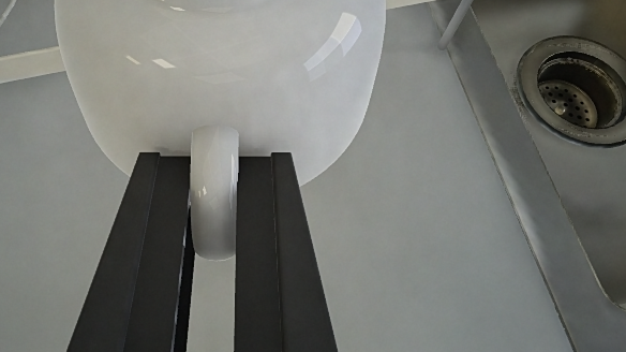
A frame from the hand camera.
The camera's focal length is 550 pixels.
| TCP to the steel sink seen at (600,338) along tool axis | 0.036 metres |
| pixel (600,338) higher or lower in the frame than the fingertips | lower |
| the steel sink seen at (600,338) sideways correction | right 0.154 metres |
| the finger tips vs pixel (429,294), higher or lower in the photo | higher |
